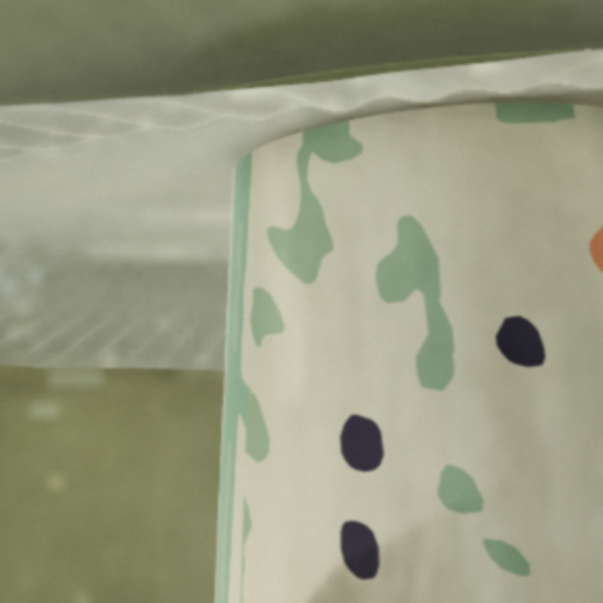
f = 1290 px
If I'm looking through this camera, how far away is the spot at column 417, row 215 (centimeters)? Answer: Roughly 15.5 centimeters from the viewpoint.
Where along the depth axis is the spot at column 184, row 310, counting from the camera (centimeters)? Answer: Depth: 28.3 centimeters.
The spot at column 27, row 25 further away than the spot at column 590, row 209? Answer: no
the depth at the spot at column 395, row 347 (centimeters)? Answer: About 15.3 centimeters.
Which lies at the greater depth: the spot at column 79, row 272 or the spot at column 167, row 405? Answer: The spot at column 167, row 405, by depth.
